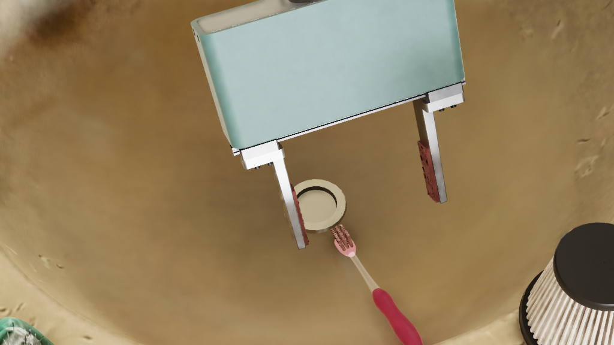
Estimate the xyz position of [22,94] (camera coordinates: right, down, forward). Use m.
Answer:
(-0.212, -0.058, 0.780)

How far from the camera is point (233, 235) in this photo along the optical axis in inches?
33.04

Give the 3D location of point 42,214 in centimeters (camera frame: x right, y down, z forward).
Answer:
(-18.8, 3.0, 74.6)

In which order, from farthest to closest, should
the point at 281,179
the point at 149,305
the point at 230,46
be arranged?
1. the point at 149,305
2. the point at 281,179
3. the point at 230,46

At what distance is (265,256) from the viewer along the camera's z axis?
2.720ft

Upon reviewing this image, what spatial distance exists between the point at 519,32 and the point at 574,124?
0.328 feet

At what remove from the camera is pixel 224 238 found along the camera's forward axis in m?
0.835

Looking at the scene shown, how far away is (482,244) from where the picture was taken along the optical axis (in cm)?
77.7

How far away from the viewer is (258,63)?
1.987 ft

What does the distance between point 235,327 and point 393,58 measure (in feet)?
0.803

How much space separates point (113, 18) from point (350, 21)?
0.304 m

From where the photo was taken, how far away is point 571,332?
1.695 ft

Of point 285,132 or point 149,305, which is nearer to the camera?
point 285,132

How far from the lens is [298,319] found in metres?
0.772

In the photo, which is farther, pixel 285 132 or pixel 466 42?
pixel 466 42

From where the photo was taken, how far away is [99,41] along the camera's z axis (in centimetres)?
84.4

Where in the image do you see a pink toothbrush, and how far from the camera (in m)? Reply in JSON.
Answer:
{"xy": [404, 335], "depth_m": 0.681}

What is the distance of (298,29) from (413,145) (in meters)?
0.283
